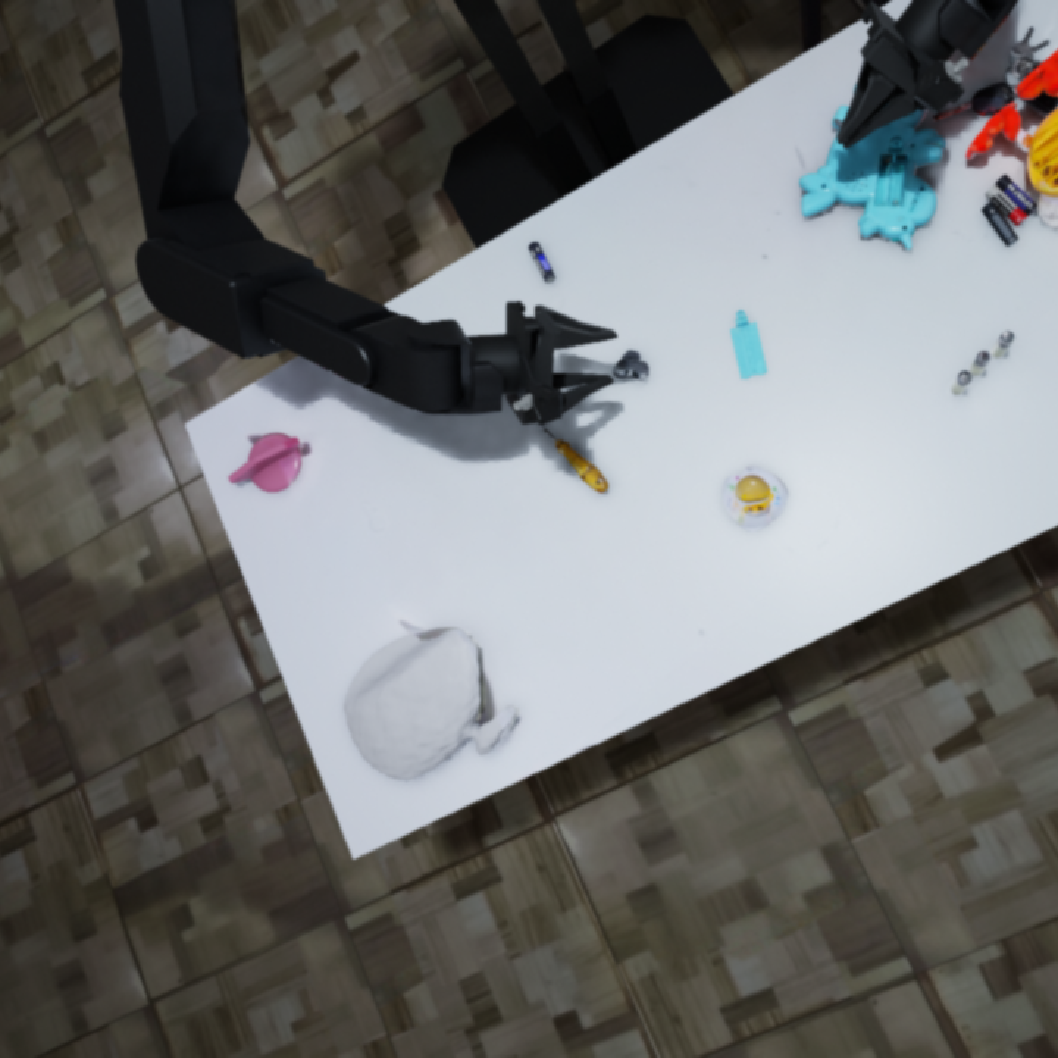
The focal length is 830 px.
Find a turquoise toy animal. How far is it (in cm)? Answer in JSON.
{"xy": [888, 177], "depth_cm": 90.2}
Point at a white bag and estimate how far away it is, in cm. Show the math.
Location: (388, 701)
Opposite edges: (384, 646), (452, 753)
Apparent span = √((452 - 384)² + (753 - 646)²) = 127 px
Actual span ≈ 15.5 cm
Distance from the camera = focal length · actual span / apparent span = 830 · 15.5 / 127 = 101.3 cm
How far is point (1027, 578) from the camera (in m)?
1.70
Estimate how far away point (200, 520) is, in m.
2.14
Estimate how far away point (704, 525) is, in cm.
92.5
